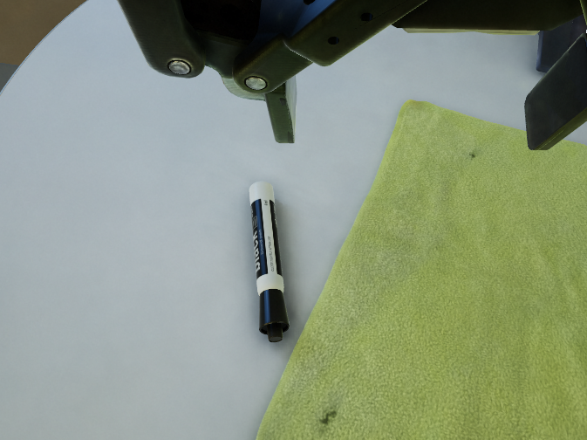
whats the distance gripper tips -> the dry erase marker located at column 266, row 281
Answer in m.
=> 0.132 metres
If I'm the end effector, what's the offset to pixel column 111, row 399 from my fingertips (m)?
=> Left: 0.147 metres, down: 0.113 metres, forward: 0.084 metres
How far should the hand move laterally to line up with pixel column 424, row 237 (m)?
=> Right: 0.045 metres
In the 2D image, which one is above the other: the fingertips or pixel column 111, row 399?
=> The fingertips
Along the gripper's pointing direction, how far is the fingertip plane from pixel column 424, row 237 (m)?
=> 0.147 metres
